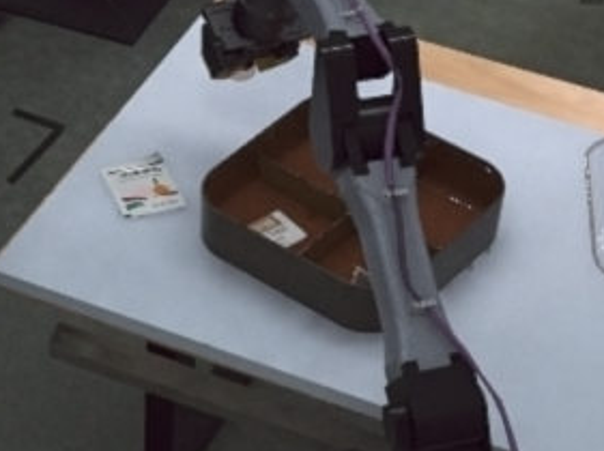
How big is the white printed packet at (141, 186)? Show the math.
Physical size ≈ 6.7 cm
Edge pixels: (114, 195), (171, 178)
Size in pixels = √((171 - 114)² + (195 - 178)²) = 59 px
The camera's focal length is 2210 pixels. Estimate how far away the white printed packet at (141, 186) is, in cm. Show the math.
Depth = focal length · physical size / size in pixels = 2210 · 6.7 / 59 = 251.0 cm
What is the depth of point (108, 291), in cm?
225.2
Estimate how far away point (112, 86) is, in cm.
349.7
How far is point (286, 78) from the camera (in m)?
2.548
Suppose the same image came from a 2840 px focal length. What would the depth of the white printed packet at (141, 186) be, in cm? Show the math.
Depth = focal length · physical size / size in pixels = 2840 · 6.7 / 59 = 322.5 cm
